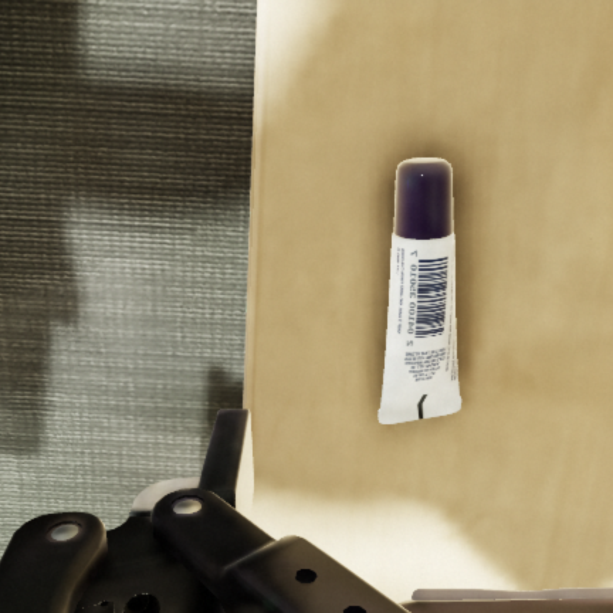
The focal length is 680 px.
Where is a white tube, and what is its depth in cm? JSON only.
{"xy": [427, 328], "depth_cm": 20.1}
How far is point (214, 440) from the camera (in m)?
0.14
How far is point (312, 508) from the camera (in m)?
0.24
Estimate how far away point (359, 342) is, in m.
0.22
